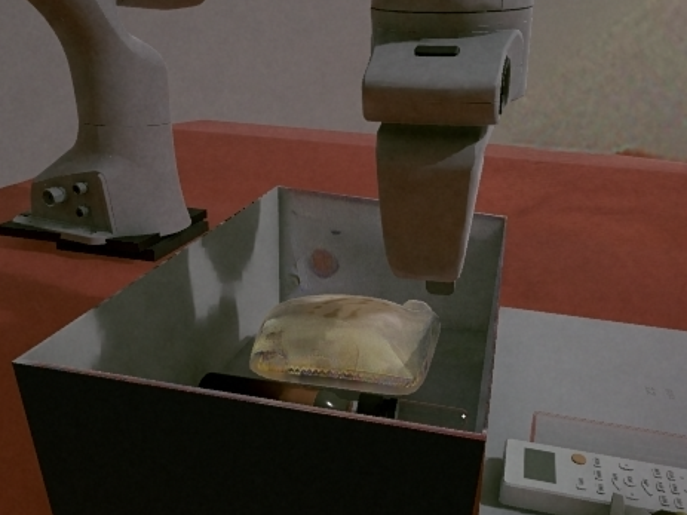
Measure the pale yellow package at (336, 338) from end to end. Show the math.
Actual size ≈ 15.1 cm
Opposite edges: (259, 329), (434, 351)
Size in pixels = sqrt((434 - 259)^2 + (351 - 329)^2) = 176 px
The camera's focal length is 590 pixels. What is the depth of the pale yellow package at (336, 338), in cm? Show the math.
Depth = focal length * actual size / size in pixels = 590 * 15.1 / 176 = 50.6 cm
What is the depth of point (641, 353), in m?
0.528
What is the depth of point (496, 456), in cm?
39.5
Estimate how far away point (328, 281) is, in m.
0.625
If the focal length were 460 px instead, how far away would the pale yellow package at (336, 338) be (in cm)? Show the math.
Depth = focal length * actual size / size in pixels = 460 * 15.1 / 176 = 39.5 cm
